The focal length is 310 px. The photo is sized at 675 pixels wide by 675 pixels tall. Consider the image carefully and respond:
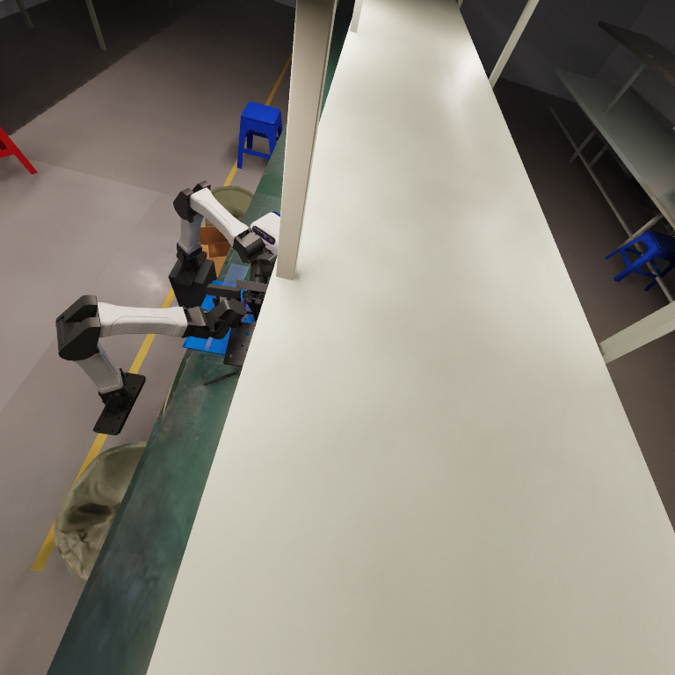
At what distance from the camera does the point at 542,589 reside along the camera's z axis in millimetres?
499

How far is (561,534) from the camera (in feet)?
1.805

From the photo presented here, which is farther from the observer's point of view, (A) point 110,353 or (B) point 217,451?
(A) point 110,353

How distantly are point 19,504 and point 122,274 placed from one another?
1.346 m

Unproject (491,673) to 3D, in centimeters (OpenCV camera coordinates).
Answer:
(21.1, 46.0, 43.1)

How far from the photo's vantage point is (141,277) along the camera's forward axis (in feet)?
6.896

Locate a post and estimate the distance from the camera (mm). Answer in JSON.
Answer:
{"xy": [291, 222], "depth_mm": 591}

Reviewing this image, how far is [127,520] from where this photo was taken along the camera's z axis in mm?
848

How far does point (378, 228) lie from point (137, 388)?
2.992 ft

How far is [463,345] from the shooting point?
2.398 ft

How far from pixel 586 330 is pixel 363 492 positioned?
0.770 meters

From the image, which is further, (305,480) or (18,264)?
(18,264)

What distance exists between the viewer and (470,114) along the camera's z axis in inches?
59.29

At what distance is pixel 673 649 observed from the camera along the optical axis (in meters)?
0.494

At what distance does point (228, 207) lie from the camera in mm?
2066

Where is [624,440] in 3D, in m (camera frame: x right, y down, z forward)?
(0.626, 0.225, 0.687)

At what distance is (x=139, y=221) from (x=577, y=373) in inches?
109.32

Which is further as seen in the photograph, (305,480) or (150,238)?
(150,238)
